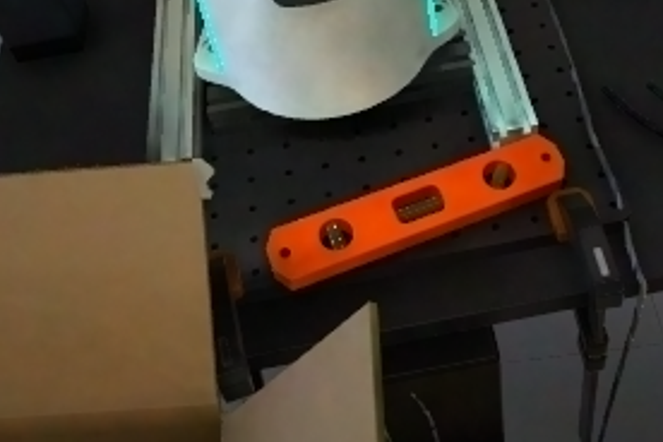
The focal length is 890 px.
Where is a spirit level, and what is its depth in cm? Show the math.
Pixel: (527, 164)
Endpoints: (271, 264), (561, 155)
Span in the image = √((561 − 271)² + (264 − 155)²) = 310 px
Actual span ≈ 19.3 cm
Distance from the camera = focal length × actual span / span in the image = 890 × 19.3 / 310 = 55.4 cm
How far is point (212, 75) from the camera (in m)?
0.607
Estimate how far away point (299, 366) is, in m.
0.324
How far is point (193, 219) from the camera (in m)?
0.359
